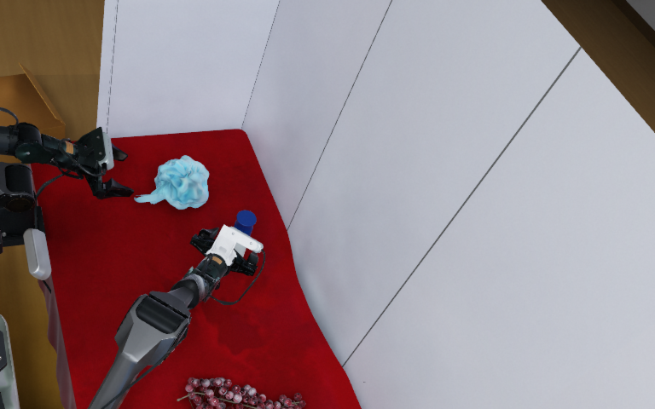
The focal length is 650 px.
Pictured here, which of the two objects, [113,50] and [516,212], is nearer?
[516,212]

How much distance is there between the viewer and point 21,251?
2330 millimetres

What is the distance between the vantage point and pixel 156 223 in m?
1.676

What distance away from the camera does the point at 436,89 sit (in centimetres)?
116.0

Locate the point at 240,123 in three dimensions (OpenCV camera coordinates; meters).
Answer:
(-0.268, -0.247, 1.998)

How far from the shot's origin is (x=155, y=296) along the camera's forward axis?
1.129 meters

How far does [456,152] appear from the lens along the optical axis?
1.133 m

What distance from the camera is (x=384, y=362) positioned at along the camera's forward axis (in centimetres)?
143.5

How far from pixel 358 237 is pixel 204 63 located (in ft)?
2.188

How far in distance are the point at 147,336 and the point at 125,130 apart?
92.5cm

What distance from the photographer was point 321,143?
5.125ft

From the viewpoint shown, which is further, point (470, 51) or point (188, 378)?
point (188, 378)

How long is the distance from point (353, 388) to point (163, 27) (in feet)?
3.281

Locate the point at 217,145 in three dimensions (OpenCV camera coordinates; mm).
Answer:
(-324, -174, 1911)

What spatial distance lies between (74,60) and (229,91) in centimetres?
147.8

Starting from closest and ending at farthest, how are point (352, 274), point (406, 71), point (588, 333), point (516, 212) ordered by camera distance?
point (588, 333)
point (516, 212)
point (406, 71)
point (352, 274)

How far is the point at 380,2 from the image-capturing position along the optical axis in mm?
1275

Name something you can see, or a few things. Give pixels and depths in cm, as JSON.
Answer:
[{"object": "light blue bath puff", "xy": [182, 191], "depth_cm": 164.6}]
